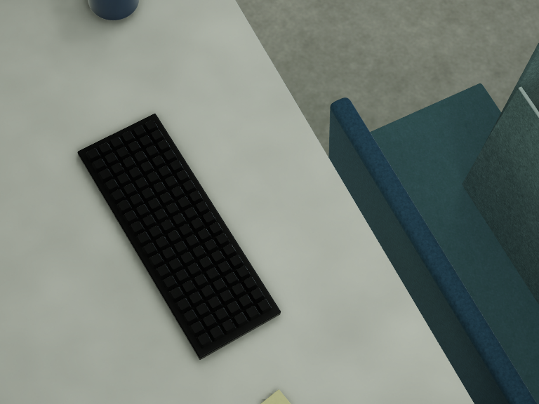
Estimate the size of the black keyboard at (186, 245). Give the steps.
Physical span ≈ 35.5 cm
Edge pixels: (119, 131), (240, 336)
Span in the image = sqrt((240 - 119)^2 + (336 - 131)^2) = 238 px
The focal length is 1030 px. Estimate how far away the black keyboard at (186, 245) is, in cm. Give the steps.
Distance = focal length * physical span / span in the image = 1030 * 35.5 / 238 = 153.6 cm
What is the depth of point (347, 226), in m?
1.496
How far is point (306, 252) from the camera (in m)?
1.477
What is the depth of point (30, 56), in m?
1.583
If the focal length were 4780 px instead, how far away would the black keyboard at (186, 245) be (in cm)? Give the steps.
Distance = focal length * physical span / span in the image = 4780 * 35.5 / 238 = 713.0 cm
